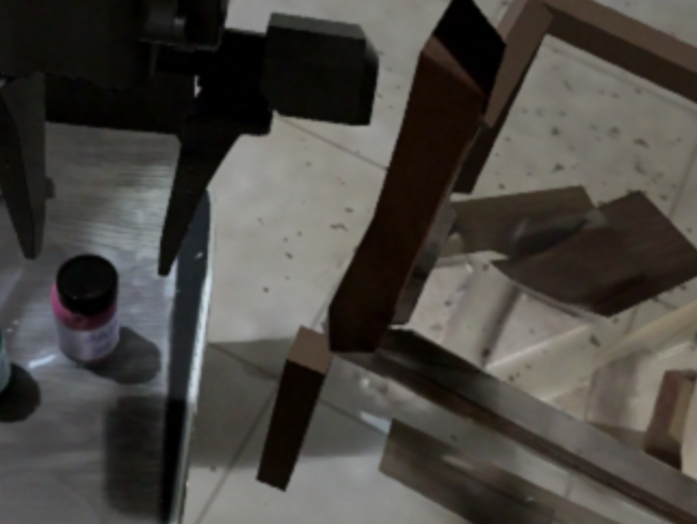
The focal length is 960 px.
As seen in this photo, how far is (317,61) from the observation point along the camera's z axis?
12.57 inches

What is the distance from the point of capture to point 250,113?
33.9 cm

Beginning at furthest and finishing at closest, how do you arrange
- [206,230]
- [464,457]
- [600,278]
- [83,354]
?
1. [600,278]
2. [464,457]
3. [206,230]
4. [83,354]

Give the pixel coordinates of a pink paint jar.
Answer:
(85,347)

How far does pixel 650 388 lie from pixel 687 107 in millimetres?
651

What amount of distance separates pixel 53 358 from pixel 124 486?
0.295 feet

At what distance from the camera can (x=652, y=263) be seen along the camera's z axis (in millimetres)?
1472

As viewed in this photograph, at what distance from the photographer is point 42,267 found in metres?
0.575

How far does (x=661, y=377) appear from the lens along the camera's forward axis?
1.362 meters

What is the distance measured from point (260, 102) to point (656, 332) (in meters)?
1.162

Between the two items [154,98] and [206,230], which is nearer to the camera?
[206,230]

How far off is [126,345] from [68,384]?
1.61 inches

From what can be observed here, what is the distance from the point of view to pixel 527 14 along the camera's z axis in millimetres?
1225

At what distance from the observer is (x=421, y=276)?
1052mm

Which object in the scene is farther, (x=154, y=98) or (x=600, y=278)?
(x=600, y=278)

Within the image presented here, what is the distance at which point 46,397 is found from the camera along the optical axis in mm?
523

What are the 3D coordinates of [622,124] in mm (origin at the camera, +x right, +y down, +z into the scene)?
(481, -240, 1732)

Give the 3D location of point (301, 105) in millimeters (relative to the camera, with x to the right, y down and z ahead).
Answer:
(-16, -52, 323)
